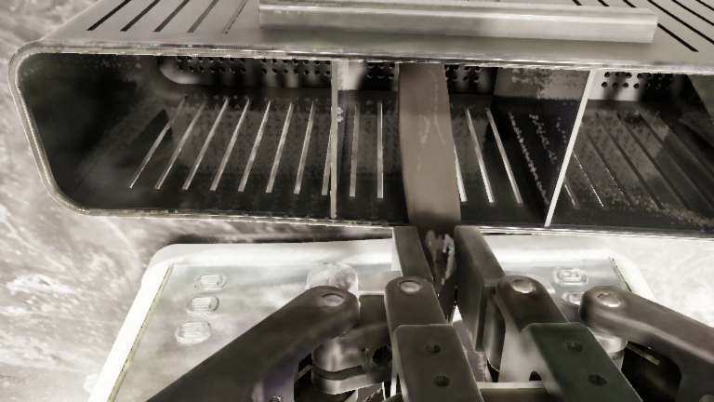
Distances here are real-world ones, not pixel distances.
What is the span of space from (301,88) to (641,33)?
0.491 ft

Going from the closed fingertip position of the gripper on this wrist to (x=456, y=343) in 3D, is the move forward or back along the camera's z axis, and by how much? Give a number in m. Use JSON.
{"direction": "back", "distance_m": 0.075}

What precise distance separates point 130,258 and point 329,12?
23.5 cm

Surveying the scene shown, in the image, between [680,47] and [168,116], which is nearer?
[680,47]

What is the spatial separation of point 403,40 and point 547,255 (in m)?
0.173

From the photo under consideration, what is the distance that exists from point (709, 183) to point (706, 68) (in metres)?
0.075

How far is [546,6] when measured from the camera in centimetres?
16.7

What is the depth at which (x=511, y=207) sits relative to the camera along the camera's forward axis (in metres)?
0.191

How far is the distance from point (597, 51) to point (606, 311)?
0.258 feet

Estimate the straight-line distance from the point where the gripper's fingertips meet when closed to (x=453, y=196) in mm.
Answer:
21

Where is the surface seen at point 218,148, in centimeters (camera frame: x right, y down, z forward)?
(-5.5, -2.1, 21.6)

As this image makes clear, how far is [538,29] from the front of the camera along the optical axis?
6.47 inches

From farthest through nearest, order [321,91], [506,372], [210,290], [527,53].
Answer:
[210,290] → [321,91] → [527,53] → [506,372]

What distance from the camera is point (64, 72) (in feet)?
0.595

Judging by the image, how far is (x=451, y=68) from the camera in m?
0.257

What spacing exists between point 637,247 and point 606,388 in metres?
0.264

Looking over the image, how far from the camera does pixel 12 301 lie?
1.168 feet

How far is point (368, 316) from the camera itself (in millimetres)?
125

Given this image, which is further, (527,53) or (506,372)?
(527,53)

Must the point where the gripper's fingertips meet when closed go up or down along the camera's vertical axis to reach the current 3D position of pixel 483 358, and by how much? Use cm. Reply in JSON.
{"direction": "down", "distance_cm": 5.2}

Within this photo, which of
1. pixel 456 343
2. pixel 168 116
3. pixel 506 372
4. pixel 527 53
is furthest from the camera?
pixel 168 116

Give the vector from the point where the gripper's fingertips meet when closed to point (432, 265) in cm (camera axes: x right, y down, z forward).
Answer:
(-0.1, 0.3, -0.7)

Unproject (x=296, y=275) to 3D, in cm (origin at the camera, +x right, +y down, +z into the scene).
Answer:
(-3.2, 3.9, 28.8)

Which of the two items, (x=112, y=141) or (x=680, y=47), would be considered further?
(x=112, y=141)

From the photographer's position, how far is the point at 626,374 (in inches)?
5.11

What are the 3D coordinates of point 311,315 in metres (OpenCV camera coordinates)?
(-0.010, 0.024, 0.115)

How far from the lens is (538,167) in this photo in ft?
0.627
